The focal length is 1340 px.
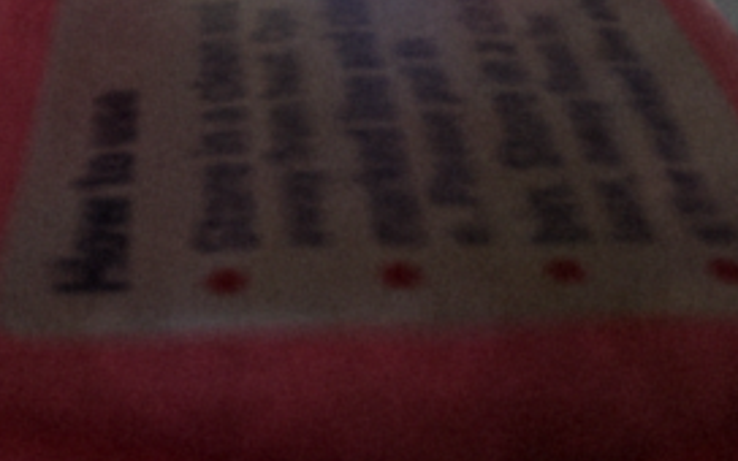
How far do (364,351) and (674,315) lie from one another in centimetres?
2.1

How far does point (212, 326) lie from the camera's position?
87mm

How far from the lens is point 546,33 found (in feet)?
0.405

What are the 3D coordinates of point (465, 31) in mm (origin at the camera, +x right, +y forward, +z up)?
(9, 123, 18)

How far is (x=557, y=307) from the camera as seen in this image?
90mm

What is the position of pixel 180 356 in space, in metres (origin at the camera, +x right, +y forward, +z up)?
(-0.012, 0.085, -0.008)

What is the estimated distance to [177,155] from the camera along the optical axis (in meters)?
0.104

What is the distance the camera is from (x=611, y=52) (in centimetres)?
12.2

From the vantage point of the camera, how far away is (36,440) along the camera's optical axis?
0.081 metres

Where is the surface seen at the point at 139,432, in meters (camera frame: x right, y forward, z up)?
(-0.014, 0.083, -0.013)

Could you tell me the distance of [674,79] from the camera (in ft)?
0.388

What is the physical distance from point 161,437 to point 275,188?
0.024 m

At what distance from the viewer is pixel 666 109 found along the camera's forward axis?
0.372 ft

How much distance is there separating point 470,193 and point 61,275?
1.21 inches

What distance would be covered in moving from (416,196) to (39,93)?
0.120 ft

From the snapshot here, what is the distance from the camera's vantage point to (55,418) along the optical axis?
8.3 centimetres

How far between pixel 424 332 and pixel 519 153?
0.91 inches
